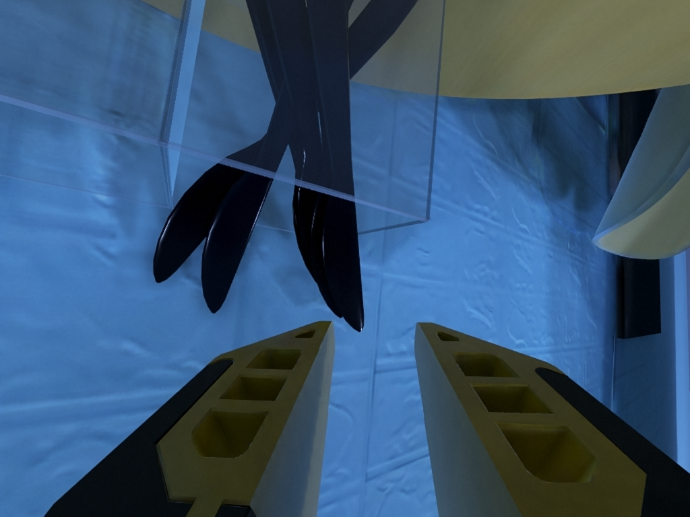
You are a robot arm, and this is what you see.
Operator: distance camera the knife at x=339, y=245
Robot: approx. 0.123 m
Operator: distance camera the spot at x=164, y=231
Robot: approx. 0.115 m
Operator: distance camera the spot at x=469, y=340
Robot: approx. 0.076 m
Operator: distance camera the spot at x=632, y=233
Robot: approx. 0.405 m
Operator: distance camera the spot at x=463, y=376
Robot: approx. 0.060 m
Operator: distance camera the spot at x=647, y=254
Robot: approx. 0.423 m
